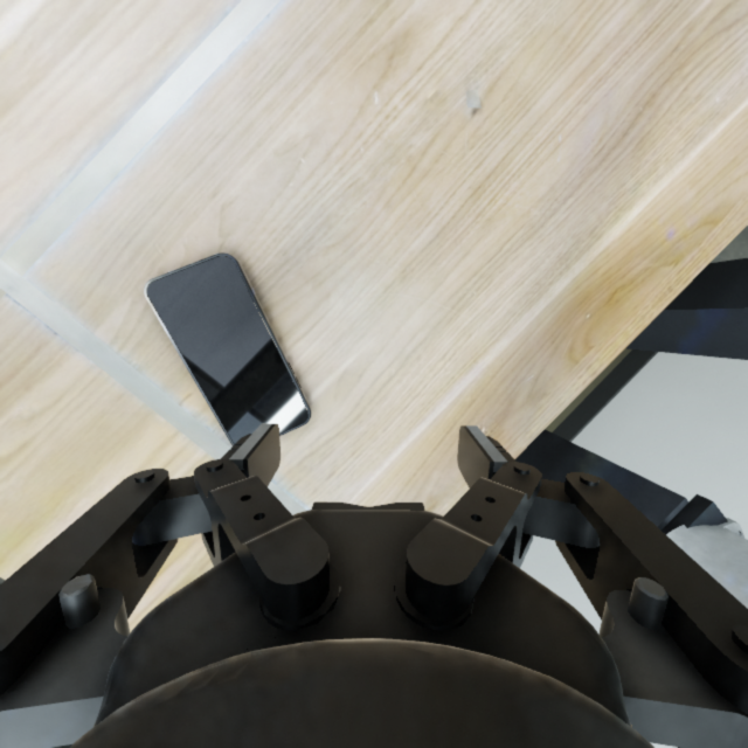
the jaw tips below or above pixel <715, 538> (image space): above
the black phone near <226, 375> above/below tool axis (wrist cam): 0.3 cm up
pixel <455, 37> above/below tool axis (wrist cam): 29.2 cm up
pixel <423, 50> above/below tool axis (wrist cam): 27.9 cm up
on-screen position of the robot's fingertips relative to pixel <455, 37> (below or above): below
